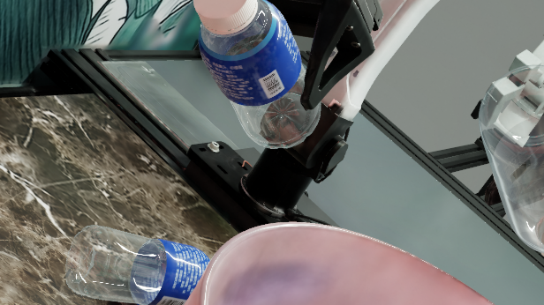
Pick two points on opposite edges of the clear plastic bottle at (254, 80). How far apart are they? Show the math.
Real size ≈ 5.8 cm
Edges: (225, 96), (300, 57)
Apparent size = sqrt((300 - 225)^2 + (96 - 57)^2) = 85 px
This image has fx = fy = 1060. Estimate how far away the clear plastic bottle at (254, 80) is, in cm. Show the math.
Depth = focal length * real size / apparent size = 1060 * 5.8 / 85 = 72.3 cm
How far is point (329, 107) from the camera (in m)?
1.091
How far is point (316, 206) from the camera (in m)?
1.257
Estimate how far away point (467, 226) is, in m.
1.531
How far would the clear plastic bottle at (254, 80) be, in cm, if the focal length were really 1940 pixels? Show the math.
Depth = focal length * real size / apparent size = 1940 * 5.8 / 85 = 132.4 cm
